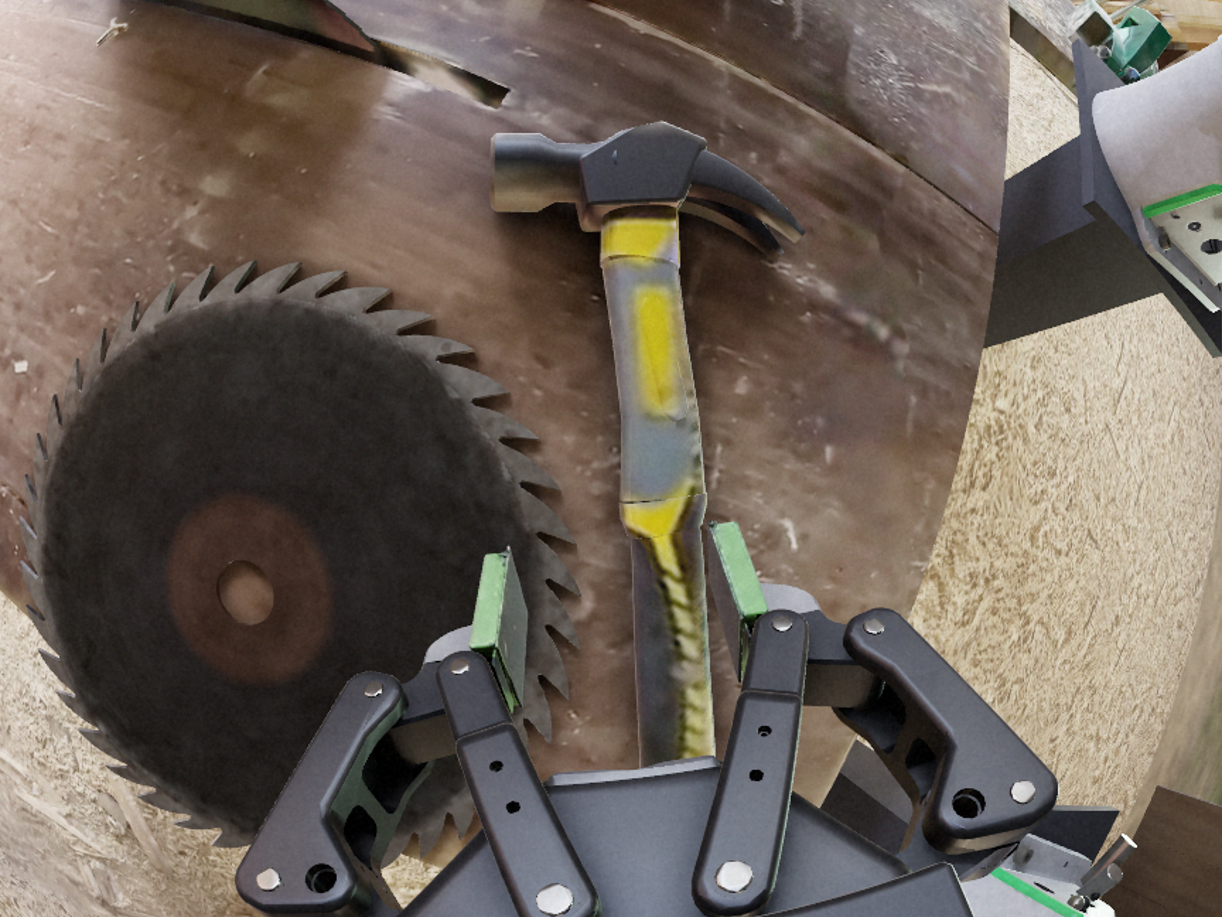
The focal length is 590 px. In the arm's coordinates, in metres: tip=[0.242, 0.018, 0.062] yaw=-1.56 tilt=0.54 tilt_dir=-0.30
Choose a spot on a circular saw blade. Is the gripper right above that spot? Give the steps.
Circular saw blade: pixel (139, 466)
Spot straight below the gripper: (581, 536)
Error right in the picture ≈ -0.190 m
Error up in the picture ≈ 0.046 m
Picture right, in the arm's axes = (cos(yaw), sin(yaw)) = (cos(-1.56), sin(-1.56)) = (0.011, -1.000)
Picture up, in the arm's axes = (-sin(yaw), cos(yaw)) = (1.000, 0.011)
Move = error right * picture right + error up * picture up = -0.190 * (0.011, -1.000) + 0.046 * (1.000, 0.011) = (0.044, 0.191) m
Goal = tip + move = (0.242, 0.018) + (0.044, 0.191) = (0.286, 0.209) m
Distance to move = sqrt(0.044^2 + 0.191^2) = 0.196 m
Lined up (within 0.02 m)? 0.196 >= 0.02, so no
